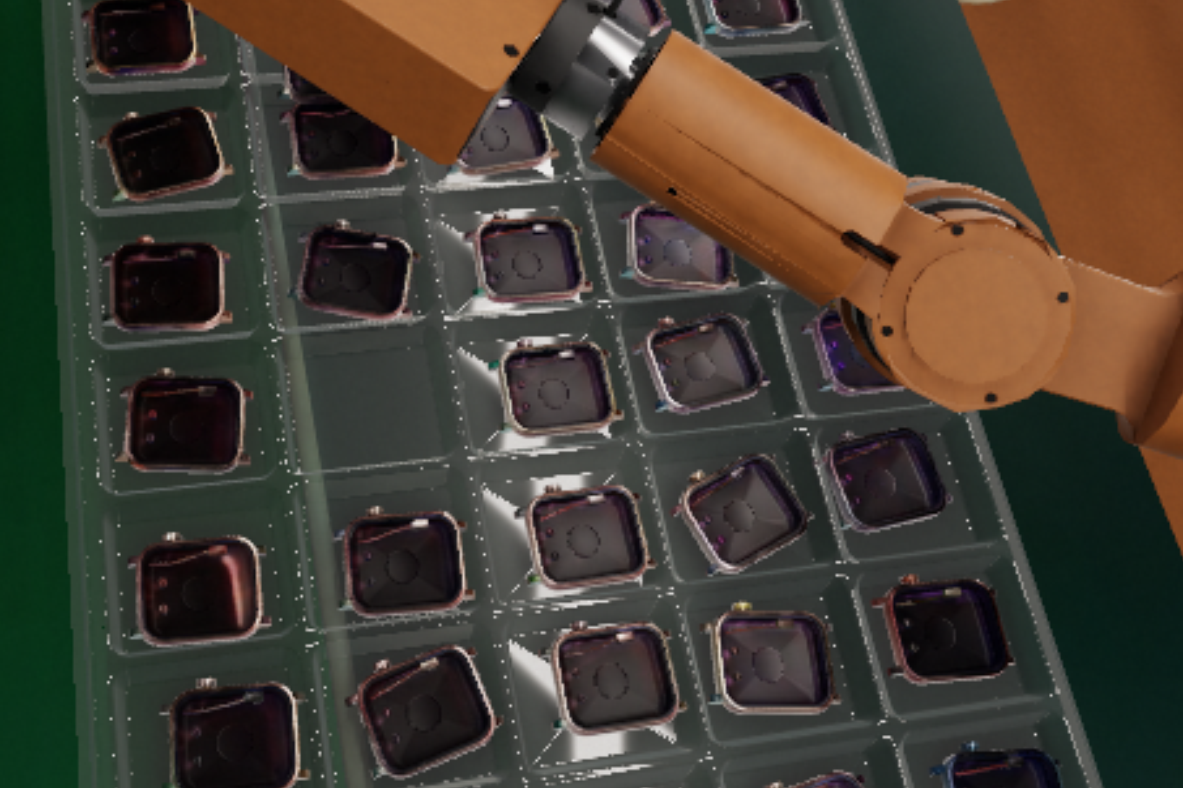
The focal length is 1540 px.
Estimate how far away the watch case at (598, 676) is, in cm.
58.5
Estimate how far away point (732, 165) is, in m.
0.475
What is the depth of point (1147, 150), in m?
1.225
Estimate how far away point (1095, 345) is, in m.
0.519
